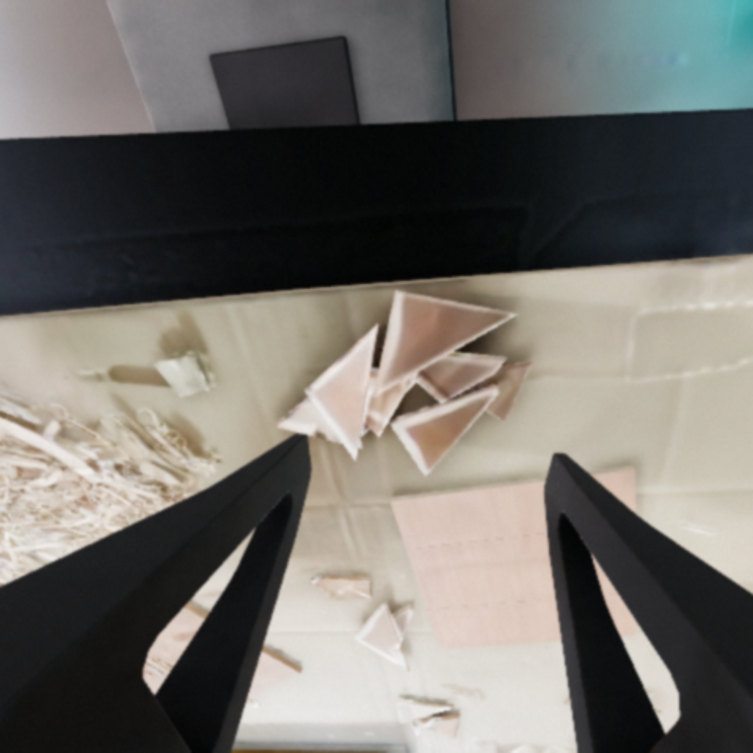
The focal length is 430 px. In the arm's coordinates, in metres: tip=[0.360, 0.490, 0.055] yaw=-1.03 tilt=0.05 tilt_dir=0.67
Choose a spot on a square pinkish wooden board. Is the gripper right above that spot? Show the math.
Square pinkish wooden board: pixel (463, 513)
Going straight down, the gripper lands at: (437, 358)
Gap right in the picture ≈ 0.019 m
Gap up in the picture ≈ -0.094 m
Picture right, in the arm's axes = (cos(yaw), sin(yaw)) = (cos(-1.03), sin(-1.03)) = (0.515, -0.857)
Picture up, in the arm's axes = (-sin(yaw), cos(yaw)) = (0.857, 0.515)
Move = gap right × picture right + gap up × picture up = 0.019 × (0.515, -0.857) + (-0.094) × (0.857, 0.515) = (-0.071, -0.065) m
Target = tip + move = (0.360, 0.490) + (-0.071, -0.065) = (0.289, 0.425) m
Distance to move = √((-0.071)² + (-0.065)²) = 0.096 m
Lined up (within 0.02 m)? 0.096 ≥ 0.02, so no
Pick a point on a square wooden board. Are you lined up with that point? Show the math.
Square wooden board: pixel (474, 631)
Going straight down, the gripper lands at: (437, 358)
Gap right in the picture ≈ 0.037 m
Gap up in the picture ≈ -0.197 m
Picture right, in the arm's axes = (cos(yaw), sin(yaw)) = (cos(-1.03), sin(-1.03)) = (0.515, -0.857)
Picture up, in the arm's axes = (-sin(yaw), cos(yaw)) = (0.857, 0.515)
Move = gap right × picture right + gap up × picture up = 0.037 × (0.515, -0.857) + (-0.197) × (0.857, 0.515) = (-0.150, -0.133) m
Target = tip + move = (0.360, 0.490) + (-0.150, -0.133) = (0.210, 0.357) m
Distance to move = √((-0.150)² + (-0.133)²) = 0.200 m
Lined up (within 0.02 m)? 0.200 ≥ 0.02, so no
